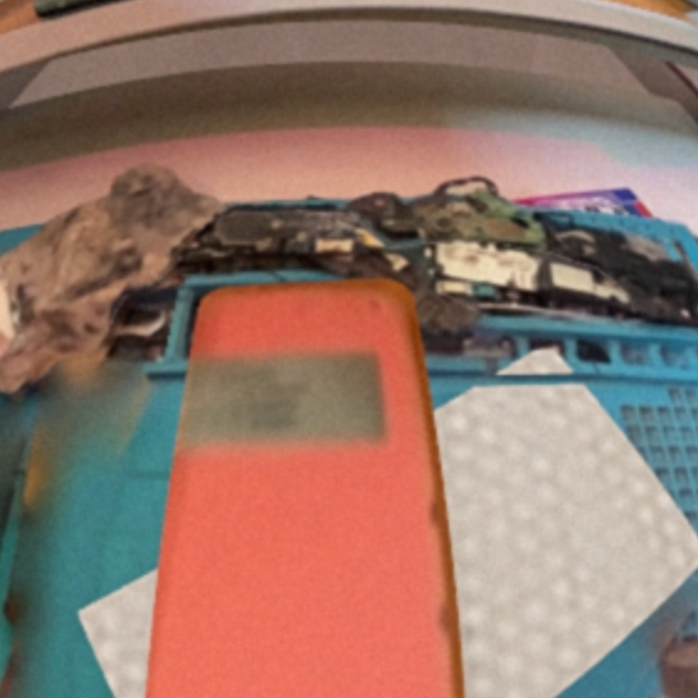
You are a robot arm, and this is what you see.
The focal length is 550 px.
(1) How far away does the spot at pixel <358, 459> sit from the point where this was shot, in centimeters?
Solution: The depth is 12.7 cm.
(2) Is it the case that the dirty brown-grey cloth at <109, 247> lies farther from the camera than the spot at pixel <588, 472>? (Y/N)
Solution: Y.
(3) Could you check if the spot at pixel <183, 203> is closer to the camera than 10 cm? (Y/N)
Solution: N.
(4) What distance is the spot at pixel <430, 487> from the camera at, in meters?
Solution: That's 0.125 m.
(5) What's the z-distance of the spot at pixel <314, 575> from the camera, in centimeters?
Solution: I'd say 11.1 cm.
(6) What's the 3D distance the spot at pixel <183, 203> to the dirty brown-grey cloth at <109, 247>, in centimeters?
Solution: 3.9 cm
